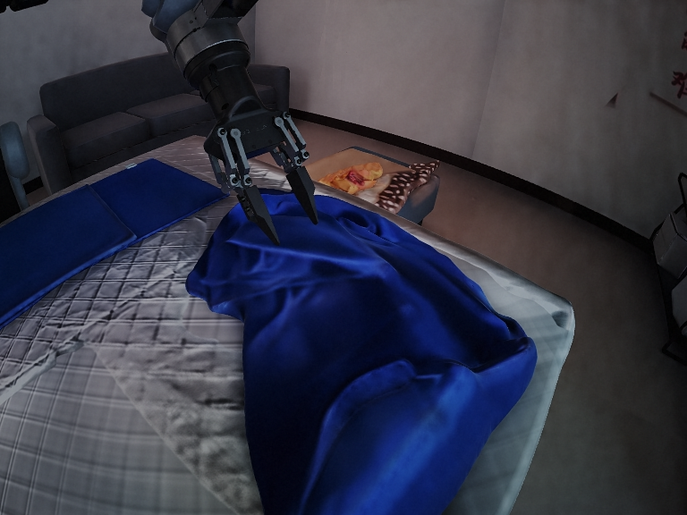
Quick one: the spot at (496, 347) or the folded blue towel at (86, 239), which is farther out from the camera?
The folded blue towel at (86, 239) is more distant.
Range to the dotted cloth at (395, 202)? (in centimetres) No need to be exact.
Maybe 141 centimetres.
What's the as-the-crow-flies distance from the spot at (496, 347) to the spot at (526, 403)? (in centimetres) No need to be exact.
~7 centimetres
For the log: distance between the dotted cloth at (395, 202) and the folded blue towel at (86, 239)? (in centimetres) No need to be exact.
That's roughly 116 centimetres.
